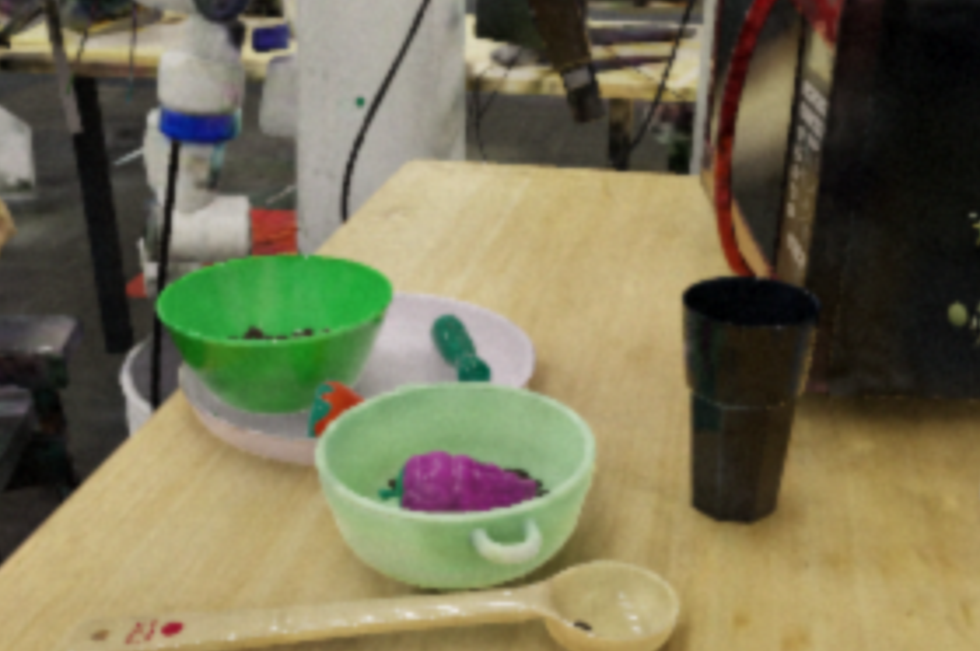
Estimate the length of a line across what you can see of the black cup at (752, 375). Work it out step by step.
Real size ≈ 14.5 cm
Edges: (752, 276), (752, 525)
Size in pixels = 525 - 276 = 249 px
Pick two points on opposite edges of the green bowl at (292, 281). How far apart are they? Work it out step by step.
Real size ≈ 13.6 cm
Edges: (168, 336), (381, 336)
Size in pixels = 381 - 168 = 213 px
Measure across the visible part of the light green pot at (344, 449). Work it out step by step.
Real size ≈ 14.2 cm
Edges: (322, 484), (591, 484)
Size in pixels = 591 - 322 = 269 px
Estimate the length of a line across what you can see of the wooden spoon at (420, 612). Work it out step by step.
Real size ≈ 28.1 cm
Edges: (115, 617), (678, 609)
Size in pixels = sqrt((678 - 115)^2 + (617 - 609)^2) = 563 px
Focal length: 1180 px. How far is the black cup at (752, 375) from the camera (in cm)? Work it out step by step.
Distance = focal length * real size / size in pixels = 1180 * 14.5 / 249 = 68.7 cm
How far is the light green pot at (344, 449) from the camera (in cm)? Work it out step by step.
Distance = focal length * real size / size in pixels = 1180 * 14.2 / 269 = 62.3 cm
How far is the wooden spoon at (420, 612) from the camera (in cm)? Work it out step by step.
Distance = focal length * real size / size in pixels = 1180 * 28.1 / 563 = 58.9 cm
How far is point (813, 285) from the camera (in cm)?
75.9
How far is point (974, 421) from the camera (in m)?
0.813
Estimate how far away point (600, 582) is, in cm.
61.3
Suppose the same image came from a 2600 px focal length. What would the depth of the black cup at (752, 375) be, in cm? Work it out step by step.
Distance = focal length * real size / size in pixels = 2600 * 14.5 / 249 = 151.4 cm
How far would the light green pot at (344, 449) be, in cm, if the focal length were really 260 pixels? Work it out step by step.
Distance = focal length * real size / size in pixels = 260 * 14.2 / 269 = 13.7 cm
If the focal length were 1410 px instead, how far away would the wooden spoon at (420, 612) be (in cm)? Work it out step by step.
Distance = focal length * real size / size in pixels = 1410 * 28.1 / 563 = 70.4 cm
